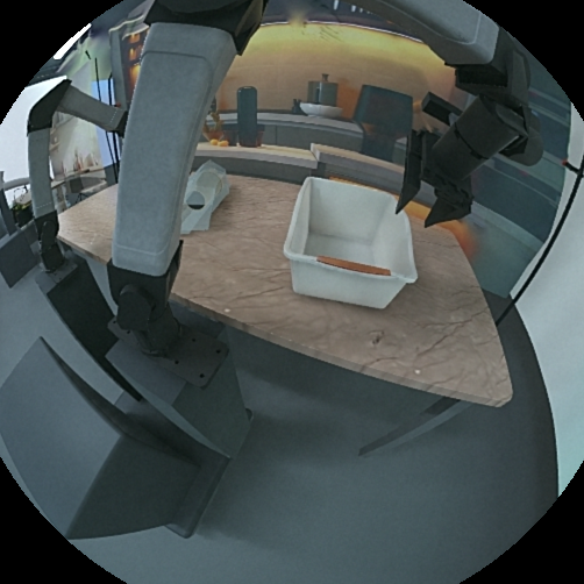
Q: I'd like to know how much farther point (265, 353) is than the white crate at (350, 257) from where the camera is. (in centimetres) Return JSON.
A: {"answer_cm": 65.4}
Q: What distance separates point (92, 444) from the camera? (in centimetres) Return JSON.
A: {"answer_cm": 21.4}
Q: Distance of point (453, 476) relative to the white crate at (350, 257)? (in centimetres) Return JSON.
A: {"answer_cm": 113.7}
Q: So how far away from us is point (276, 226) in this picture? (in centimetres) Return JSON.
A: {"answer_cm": 56.4}
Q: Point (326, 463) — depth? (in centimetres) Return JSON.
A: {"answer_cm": 75.2}
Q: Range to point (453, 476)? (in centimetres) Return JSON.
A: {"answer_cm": 64.7}
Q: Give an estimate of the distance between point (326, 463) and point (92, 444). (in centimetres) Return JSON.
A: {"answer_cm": 83.6}
